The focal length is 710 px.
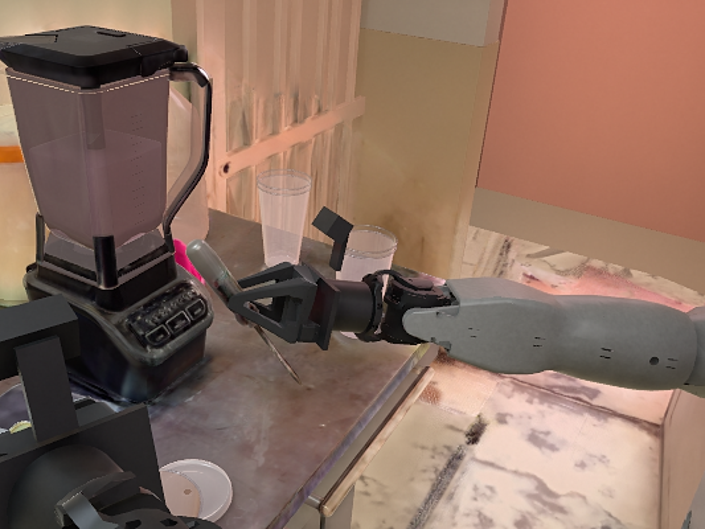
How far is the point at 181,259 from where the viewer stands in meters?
1.197

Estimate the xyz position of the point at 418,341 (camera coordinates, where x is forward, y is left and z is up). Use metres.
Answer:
(0.800, -0.074, -0.087)

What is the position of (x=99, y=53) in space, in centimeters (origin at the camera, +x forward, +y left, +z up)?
(74.7, 27.0, 22.5)

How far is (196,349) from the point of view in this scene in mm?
981

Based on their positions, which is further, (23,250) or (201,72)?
(23,250)

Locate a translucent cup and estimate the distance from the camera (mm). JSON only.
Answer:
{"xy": [356, 242], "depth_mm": 1096}

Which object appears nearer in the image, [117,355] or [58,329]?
[58,329]

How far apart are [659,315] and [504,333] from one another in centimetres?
18.2

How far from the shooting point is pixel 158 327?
0.897 metres

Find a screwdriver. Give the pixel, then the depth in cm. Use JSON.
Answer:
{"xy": [200, 251], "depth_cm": 67.9}

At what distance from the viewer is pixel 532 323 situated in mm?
784

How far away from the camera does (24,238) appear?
104.4cm

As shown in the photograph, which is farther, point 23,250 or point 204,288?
point 23,250

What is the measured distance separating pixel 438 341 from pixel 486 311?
6.1 cm

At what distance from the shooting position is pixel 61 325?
0.334 metres

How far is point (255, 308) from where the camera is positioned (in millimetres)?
734

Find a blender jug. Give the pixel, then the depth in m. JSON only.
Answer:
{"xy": [103, 155], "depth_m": 0.789}

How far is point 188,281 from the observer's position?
0.975m

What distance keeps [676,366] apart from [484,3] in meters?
1.662

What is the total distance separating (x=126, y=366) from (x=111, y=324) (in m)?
0.062
